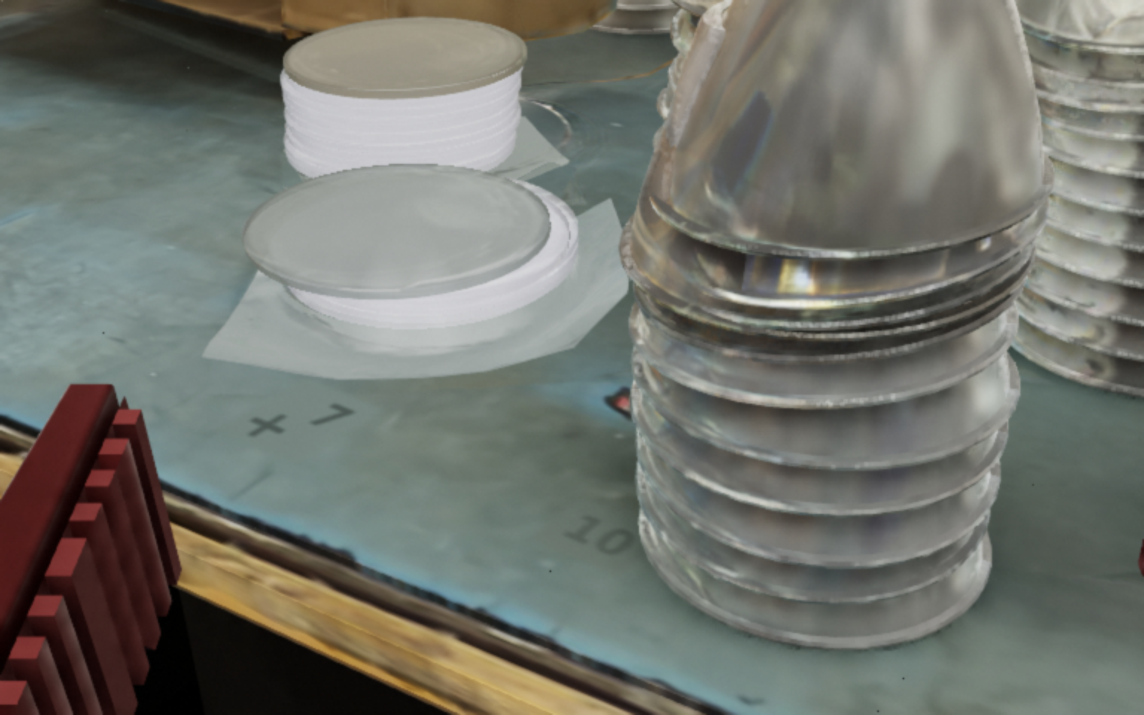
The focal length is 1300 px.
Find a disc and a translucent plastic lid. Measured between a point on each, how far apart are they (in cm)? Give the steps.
Disc: at (464, 52), depth ≈ 45.9 cm
Translucent plastic lid: at (486, 225), depth ≈ 36.8 cm
Gap in the image plane ≈ 7.2 cm
Depth gap = 45.9 - 36.8 = 9.1 cm
Total distance = sqrt(gap in the image plane^2 + depth gap^2) = sqrt(7.2^2 + 9.1^2) = 11.6 cm
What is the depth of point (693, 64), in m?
0.234
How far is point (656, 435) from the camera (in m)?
0.261
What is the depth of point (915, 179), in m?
0.210
